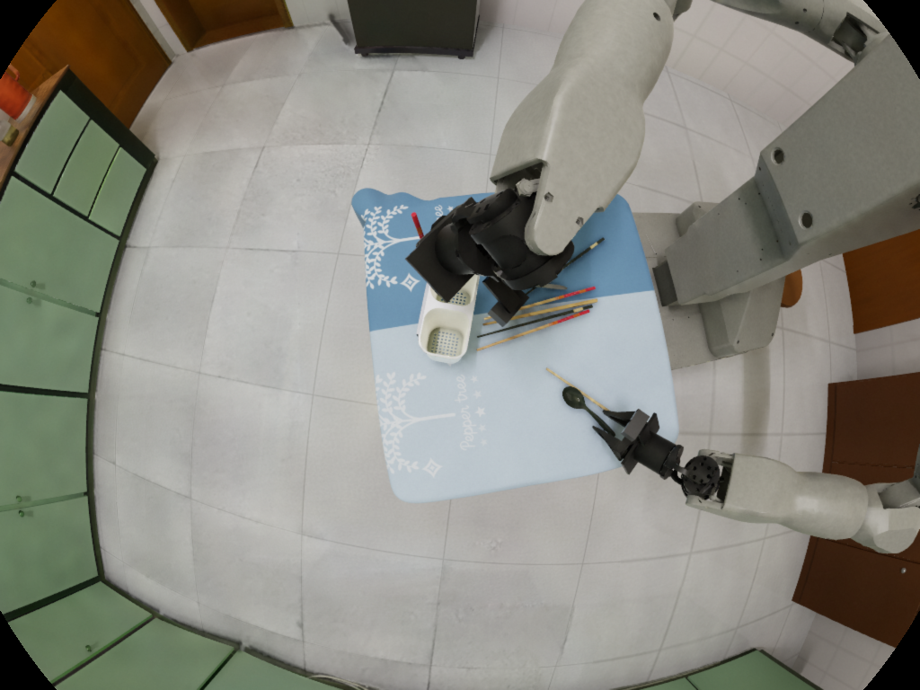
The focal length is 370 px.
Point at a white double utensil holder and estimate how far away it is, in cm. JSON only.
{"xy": [457, 322], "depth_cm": 61.3}
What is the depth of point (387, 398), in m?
0.64
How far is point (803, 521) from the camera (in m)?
0.33
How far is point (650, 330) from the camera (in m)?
0.68
